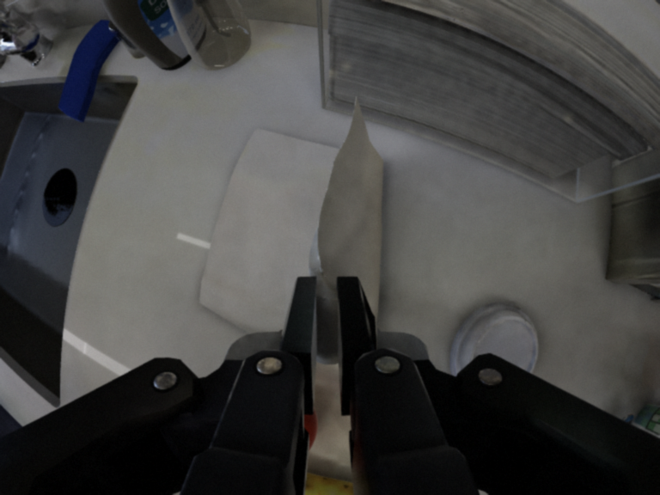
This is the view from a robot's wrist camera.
Between pixel column 82, row 222 and the clear paper towel holder located at column 607, row 149, the more distant from the lens is pixel column 82, row 222.
Between pixel column 82, row 222 and pixel column 131, row 377, the distance is 21.6 inches.
Compared with pixel column 338, row 275, the blue sponge located at column 75, row 81 is farther from the lens by 4.9 inches.
Of pixel column 80, row 140 and pixel column 131, row 377, the one farther from the camera is pixel column 80, row 140.
The distance between the camera and pixel column 113, row 269 comes out to 9.7 inches.
